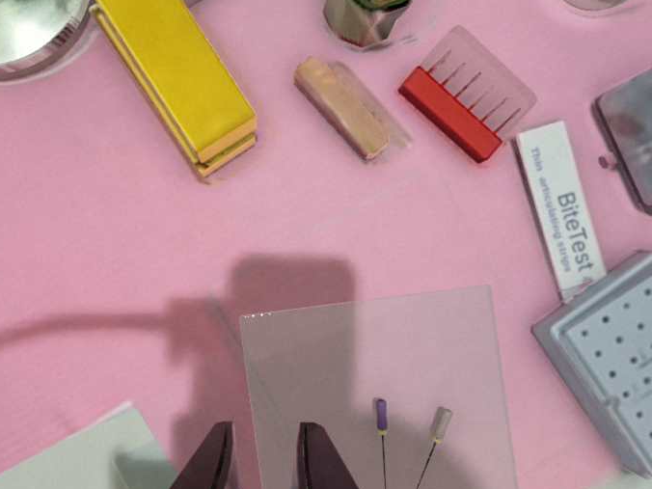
How much is the width of the tan rectangular block at (347,115) (centimeters)? Reply in plain English.
Answer:
1.1 cm wide.
Please determine how far apart the tan rectangular block at (347,115) and the white articulating paper booklet at (566,235) are. (in centimeters) Reply in plain English.
Answer:
About 9.1 cm, straight-line.
Say the depth of the tan rectangular block at (347,115). (in centimeters) Reply in plain English.
Answer:
Roughly 17.9 cm from the viewpoint.
Of the two, the yellow box at (140,2) and the white articulating paper booklet, which one is farther back? Reply in plain English.
Answer:
The white articulating paper booklet, it's more distant.
What's the biggest dimension of the tan rectangular block at (347,115) (centimeters)? Reply in plain English.
Answer:
Around 4.6 cm, longest side.
The red bur stand — how wide is it in reality (centimeters)? Reply in plain English.
Answer:
The red bur stand: about 4.0 cm.
For a two-finger grasp, how wide is the white articulating paper booklet (centimeters)? Reply in plain English.
Answer:
About 1.9 cm across.
